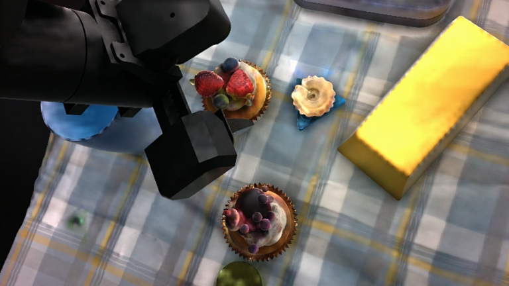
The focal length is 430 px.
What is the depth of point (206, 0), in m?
0.25
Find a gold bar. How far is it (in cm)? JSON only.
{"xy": [453, 78], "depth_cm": 36.6}
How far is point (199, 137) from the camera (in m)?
0.28
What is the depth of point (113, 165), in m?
0.46
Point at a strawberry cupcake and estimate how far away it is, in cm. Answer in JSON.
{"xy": [239, 92], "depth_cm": 38.0}
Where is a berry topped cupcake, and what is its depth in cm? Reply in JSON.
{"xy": [246, 216], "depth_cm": 35.8}
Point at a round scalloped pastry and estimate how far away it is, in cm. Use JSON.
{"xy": [321, 93], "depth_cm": 41.6}
